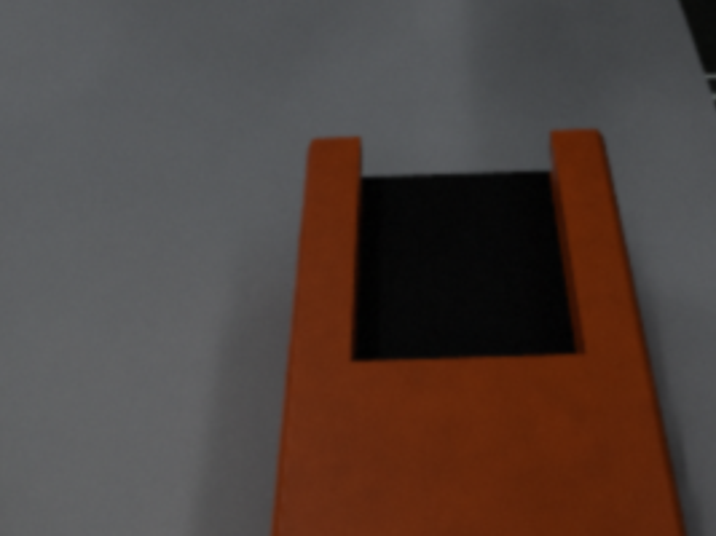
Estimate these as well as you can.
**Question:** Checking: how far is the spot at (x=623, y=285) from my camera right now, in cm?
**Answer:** 15.0 centimetres.

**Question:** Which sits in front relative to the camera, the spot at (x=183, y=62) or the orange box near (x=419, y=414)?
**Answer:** The orange box near (x=419, y=414).

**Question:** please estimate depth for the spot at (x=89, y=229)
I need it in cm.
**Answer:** 22.2 centimetres.

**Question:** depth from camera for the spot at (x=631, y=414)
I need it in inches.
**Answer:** 5.3 inches.

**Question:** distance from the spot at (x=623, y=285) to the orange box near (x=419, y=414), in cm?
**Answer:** 3.8 centimetres.

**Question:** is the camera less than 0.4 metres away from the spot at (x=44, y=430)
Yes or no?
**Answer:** Yes.

